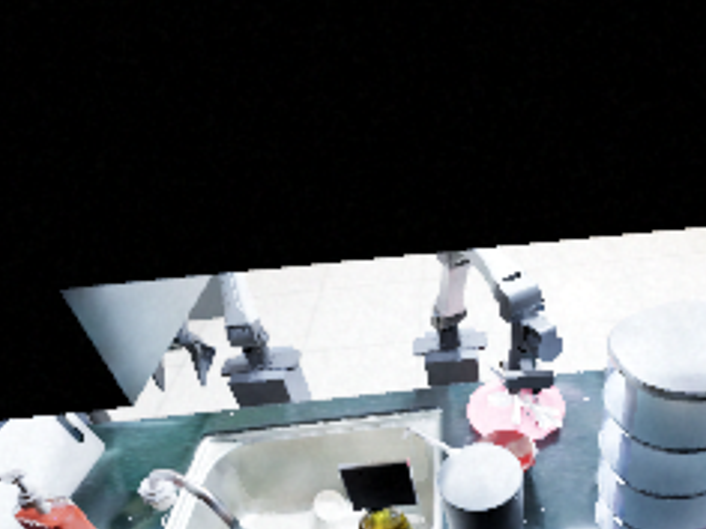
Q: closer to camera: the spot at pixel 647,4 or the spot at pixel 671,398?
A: the spot at pixel 647,4
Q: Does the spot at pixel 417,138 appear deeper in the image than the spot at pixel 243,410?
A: no
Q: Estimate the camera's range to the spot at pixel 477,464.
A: 33.9 in
